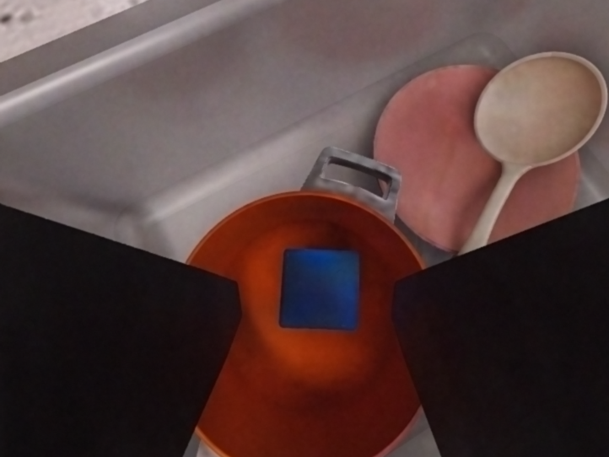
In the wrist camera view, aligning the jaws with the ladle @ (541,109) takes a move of 104 mm to the right and 44 mm up.
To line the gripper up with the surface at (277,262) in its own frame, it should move 20 mm to the left and 22 mm down.
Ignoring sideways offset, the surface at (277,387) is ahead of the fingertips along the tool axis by 20 mm.
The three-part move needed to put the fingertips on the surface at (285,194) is 11 mm to the left, 20 mm up and 28 mm forward.
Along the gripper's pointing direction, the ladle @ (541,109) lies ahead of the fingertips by 79 mm.
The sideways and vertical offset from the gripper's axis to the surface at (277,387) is 18 mm to the left and 64 mm down.
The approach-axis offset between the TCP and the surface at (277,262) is 51 mm.
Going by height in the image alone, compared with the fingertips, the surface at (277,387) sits lower.
